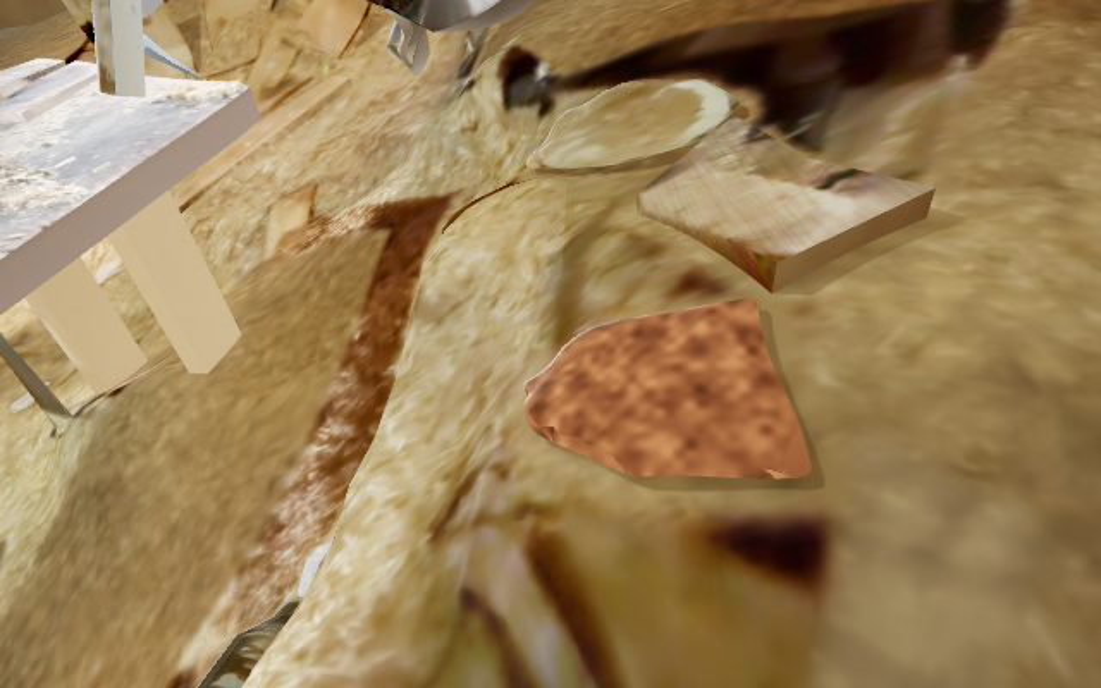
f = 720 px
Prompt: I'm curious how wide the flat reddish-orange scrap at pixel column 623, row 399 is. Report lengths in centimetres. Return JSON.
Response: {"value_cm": 14.6}

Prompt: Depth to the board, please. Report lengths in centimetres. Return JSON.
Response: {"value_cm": 53.4}

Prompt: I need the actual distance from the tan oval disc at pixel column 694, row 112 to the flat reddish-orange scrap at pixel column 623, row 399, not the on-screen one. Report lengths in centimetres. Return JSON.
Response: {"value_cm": 47.2}

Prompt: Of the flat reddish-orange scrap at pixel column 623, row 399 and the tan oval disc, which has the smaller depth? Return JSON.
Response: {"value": "flat reddish-orange scrap"}

